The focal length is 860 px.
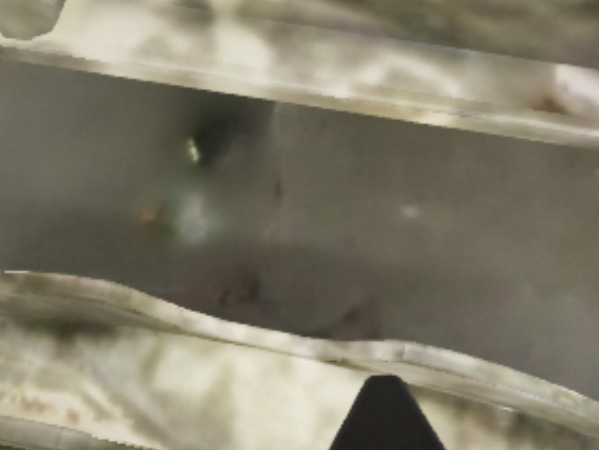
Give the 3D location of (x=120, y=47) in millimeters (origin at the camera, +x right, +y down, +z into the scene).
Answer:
(-25, -25, 127)

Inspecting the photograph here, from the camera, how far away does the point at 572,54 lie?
0.384 feet

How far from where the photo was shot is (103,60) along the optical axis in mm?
127

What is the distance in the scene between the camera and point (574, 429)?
0.577ft

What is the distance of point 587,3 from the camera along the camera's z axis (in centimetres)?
10.7

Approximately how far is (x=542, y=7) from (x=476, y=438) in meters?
0.09

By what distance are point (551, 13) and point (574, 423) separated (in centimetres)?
9.2

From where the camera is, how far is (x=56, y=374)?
0.581ft

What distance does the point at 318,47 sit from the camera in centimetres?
12.4

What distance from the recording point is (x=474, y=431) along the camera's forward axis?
166 millimetres

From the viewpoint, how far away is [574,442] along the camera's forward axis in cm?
17.8

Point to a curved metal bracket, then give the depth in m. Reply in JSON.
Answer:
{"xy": [7, 374], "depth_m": 0.186}

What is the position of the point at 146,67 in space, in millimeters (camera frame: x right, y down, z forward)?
(-21, -22, 126)
